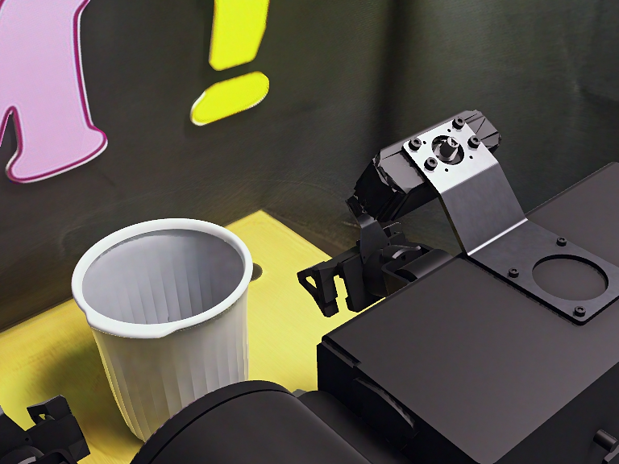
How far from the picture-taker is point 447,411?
377 millimetres

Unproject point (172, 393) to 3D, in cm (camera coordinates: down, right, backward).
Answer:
(21.2, -17.9, -108.4)

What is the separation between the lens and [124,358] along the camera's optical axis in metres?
1.054

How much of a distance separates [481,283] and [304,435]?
13.7 cm

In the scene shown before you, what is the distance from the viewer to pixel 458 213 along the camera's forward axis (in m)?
0.467

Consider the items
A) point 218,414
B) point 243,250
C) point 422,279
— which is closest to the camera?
point 218,414

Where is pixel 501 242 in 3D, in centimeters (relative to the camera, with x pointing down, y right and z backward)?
(0.6, 11.0, -47.4)

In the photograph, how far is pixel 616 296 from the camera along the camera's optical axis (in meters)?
0.433

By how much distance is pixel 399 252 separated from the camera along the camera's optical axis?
947mm

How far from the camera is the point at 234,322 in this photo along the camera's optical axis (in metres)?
1.075

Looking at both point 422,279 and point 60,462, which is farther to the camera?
point 60,462

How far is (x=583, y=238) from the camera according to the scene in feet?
1.573

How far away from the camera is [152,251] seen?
3.942 feet

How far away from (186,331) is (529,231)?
617mm

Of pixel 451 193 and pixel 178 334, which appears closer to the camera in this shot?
pixel 451 193

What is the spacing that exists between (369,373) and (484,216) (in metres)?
0.132

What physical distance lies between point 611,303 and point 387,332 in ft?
0.392

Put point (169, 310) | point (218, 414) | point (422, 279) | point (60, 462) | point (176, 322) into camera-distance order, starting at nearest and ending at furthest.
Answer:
point (218, 414)
point (422, 279)
point (60, 462)
point (176, 322)
point (169, 310)

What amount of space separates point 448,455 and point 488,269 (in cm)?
12.4

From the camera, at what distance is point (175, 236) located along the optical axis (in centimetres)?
119.5

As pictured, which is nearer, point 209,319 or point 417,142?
point 417,142

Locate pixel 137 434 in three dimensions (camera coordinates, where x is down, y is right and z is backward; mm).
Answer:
(289, -245, -1176)

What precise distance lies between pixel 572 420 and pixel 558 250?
0.355ft
